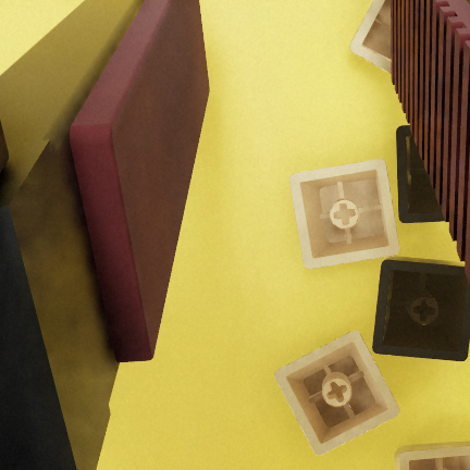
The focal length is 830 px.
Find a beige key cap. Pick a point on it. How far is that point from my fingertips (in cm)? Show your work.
Where the fingertips would meet: pixel (296, 21), depth ≈ 12.3 cm
Beige key cap: pixel (334, 234), depth ≈ 15.9 cm
Ahead = object depth - fingertip depth = 15.9 - 12.3 = 3.6 cm
Right of the fingertips ≈ 0.7 cm
Down from the fingertips ≈ 3.2 cm
Straight-line distance = √(ahead² + right² + down²) = √(3.6² + 0.7² + 3.2²) = 4.9 cm
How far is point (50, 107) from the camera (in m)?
0.061
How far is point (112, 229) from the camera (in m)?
0.063
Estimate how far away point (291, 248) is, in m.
0.161
